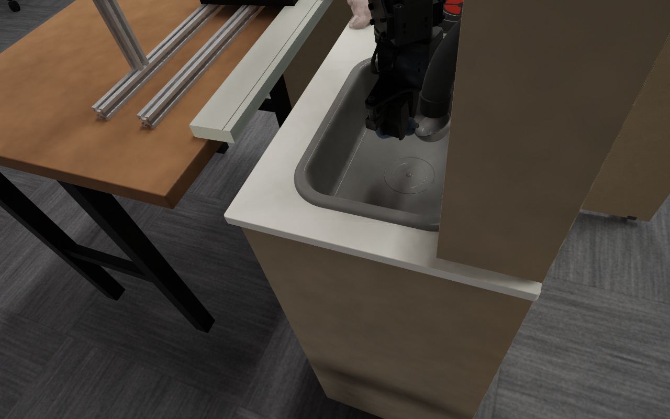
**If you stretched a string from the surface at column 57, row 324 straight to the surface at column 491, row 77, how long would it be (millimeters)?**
1238 mm

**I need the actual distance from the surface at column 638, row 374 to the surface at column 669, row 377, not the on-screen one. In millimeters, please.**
55 mm

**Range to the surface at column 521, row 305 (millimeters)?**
342 mm

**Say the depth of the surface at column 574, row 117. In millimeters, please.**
202 mm

